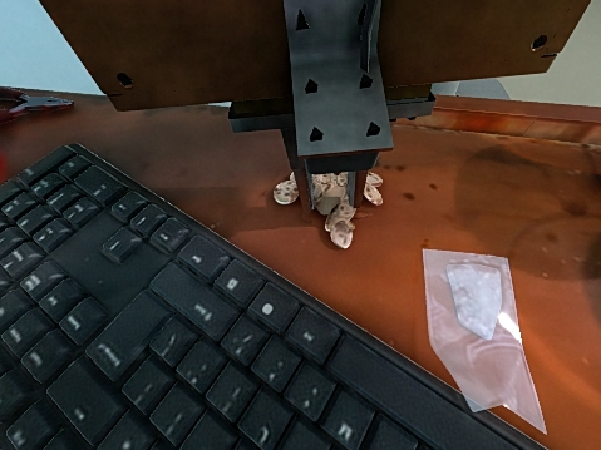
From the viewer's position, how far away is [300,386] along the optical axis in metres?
0.119

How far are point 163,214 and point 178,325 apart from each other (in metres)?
0.070

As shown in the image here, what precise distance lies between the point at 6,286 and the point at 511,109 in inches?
15.11

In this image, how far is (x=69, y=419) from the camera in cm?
12.4

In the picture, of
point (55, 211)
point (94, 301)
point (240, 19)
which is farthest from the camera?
point (55, 211)

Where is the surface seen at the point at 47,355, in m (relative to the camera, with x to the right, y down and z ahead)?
(-0.119, 0.062, 0.138)

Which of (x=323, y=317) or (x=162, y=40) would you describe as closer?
(x=162, y=40)

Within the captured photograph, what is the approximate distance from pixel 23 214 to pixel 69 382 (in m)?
0.119

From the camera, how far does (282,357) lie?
126 millimetres

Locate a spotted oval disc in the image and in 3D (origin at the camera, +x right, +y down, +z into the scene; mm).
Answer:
[340, 216], at (28, -6, 176)

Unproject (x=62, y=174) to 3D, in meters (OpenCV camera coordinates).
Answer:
(-0.166, -0.035, 0.202)

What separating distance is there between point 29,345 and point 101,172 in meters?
0.109

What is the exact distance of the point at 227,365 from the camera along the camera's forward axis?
0.127 m

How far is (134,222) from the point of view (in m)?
0.172

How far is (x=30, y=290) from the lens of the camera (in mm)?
156

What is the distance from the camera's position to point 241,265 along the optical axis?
15.1cm

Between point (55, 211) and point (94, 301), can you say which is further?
point (55, 211)

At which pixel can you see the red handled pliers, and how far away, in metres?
[49,103], 0.259 metres

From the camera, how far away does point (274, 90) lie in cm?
9.4
